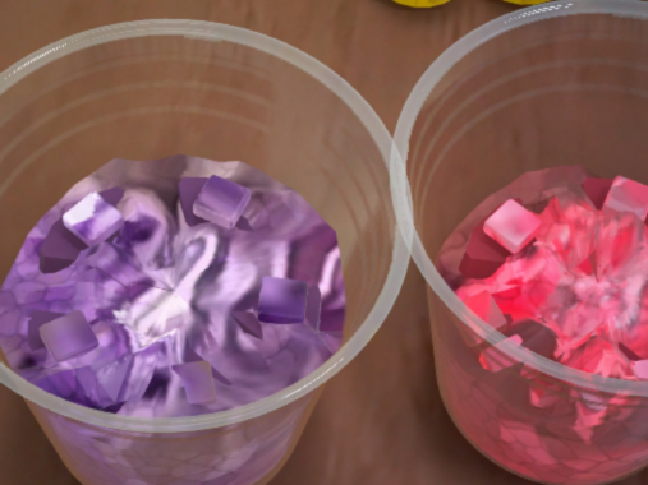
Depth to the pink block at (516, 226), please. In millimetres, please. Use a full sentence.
By my estimate, the pink block at (516, 226) is 389 millimetres from the camera.
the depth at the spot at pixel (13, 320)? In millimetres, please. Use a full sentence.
The spot at pixel (13, 320) has a depth from the camera of 365 millimetres.
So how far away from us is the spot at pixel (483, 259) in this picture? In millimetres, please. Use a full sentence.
Seen from the camera, the spot at pixel (483, 259) lies at a depth of 390 millimetres.
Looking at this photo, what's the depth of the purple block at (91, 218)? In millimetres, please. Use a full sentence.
The distance from the camera to the purple block at (91, 218) is 370 millimetres.
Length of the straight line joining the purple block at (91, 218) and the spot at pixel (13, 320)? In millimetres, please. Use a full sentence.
In the real scene, the purple block at (91, 218) and the spot at pixel (13, 320) are separated by 28 millimetres, point to point.
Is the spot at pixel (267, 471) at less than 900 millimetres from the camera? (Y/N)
Y
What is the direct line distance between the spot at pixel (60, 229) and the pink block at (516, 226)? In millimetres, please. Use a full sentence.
distance from the spot at pixel (60, 229) to the pink block at (516, 226) is roughly 104 millimetres
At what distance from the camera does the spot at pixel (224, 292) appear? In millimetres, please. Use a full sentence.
The spot at pixel (224, 292) lies at roughly 366 millimetres from the camera.
